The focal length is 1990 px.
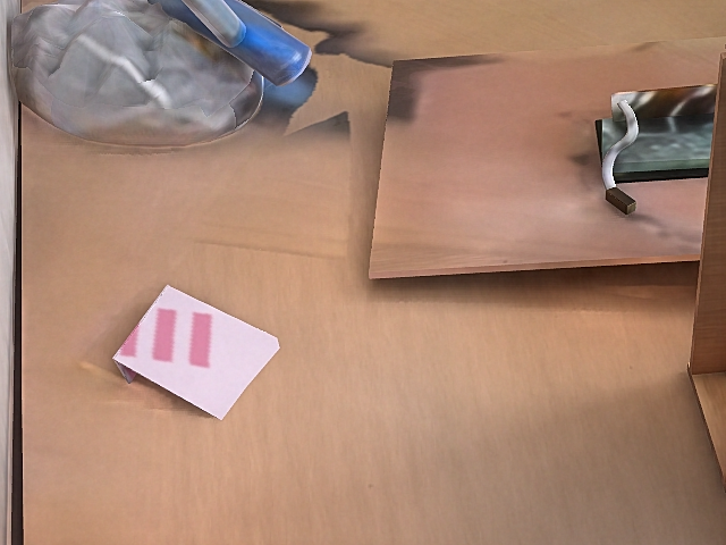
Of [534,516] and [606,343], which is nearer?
[534,516]

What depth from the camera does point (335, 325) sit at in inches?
54.73

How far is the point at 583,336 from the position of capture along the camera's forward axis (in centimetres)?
137.0

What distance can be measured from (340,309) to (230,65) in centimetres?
26.8

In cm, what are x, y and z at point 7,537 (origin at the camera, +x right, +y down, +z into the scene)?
(-22.3, 16.6, 125.0)

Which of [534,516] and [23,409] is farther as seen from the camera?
[23,409]

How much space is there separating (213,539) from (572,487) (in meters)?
0.228

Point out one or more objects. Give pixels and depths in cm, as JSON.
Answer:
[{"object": "wooden panel", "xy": [518, 153], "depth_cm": 147.8}, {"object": "leaflet", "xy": [212, 353], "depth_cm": 135.7}]

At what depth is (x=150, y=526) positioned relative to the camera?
49.15 inches

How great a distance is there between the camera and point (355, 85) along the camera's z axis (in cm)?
162.4

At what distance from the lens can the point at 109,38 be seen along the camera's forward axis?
1.571 meters

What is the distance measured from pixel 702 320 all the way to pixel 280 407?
0.284 m

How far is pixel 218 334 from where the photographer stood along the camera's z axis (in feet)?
4.509

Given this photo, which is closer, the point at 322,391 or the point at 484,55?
the point at 322,391

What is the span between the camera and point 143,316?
4.611ft

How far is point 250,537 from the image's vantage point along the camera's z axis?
1.238 meters

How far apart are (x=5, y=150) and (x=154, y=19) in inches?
7.18

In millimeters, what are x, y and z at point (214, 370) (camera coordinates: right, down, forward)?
(-100, 66, 1347)
